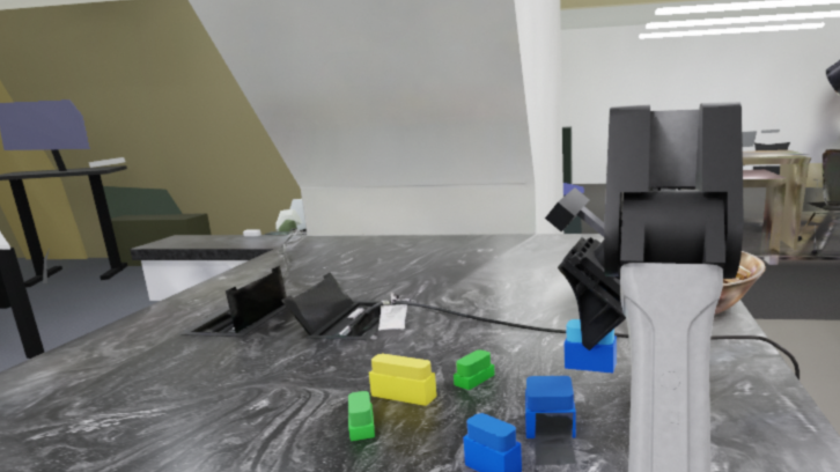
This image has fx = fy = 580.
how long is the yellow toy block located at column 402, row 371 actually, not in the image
101 mm
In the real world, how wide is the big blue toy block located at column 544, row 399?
62 mm
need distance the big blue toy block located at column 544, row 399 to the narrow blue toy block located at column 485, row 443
106 mm
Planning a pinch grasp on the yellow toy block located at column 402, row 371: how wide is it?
65 mm
